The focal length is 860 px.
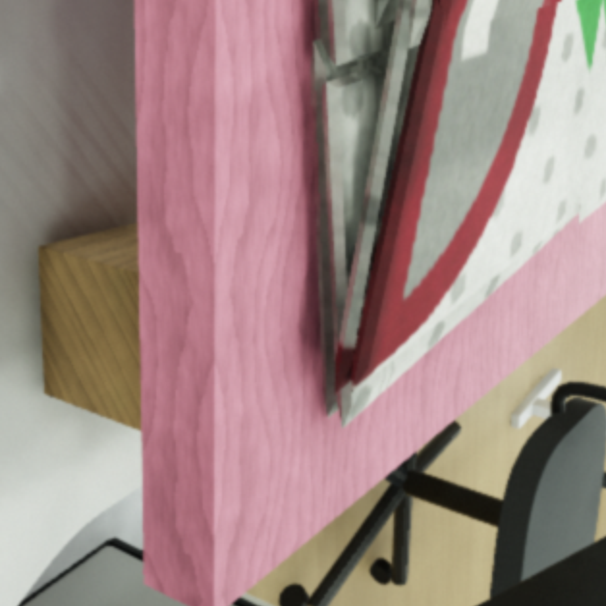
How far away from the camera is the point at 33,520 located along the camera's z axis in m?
0.249

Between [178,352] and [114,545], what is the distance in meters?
0.646

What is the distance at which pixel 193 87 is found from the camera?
0.512 ft

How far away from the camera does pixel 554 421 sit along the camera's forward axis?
1.617 metres

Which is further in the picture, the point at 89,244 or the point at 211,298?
the point at 89,244

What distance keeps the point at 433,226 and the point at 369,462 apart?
2.81 inches

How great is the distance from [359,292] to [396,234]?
0.015 m

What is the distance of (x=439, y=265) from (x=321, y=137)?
0.144ft

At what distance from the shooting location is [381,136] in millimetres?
172

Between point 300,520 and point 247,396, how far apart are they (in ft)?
0.138

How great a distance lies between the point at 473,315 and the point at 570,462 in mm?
1462

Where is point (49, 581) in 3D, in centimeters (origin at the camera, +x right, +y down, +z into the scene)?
(-19.4, 21.4, 74.3)

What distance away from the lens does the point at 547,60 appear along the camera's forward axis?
216mm

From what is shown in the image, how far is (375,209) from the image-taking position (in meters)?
0.177

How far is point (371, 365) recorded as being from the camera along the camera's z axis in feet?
0.610

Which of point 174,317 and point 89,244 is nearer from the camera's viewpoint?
point 174,317

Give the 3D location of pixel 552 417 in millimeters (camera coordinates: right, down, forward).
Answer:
(477, 219, 1633)

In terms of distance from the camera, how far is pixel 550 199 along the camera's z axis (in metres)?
0.252

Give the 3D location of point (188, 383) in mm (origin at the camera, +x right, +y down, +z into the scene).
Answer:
(-22, 15, 176)

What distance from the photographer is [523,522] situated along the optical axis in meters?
1.488
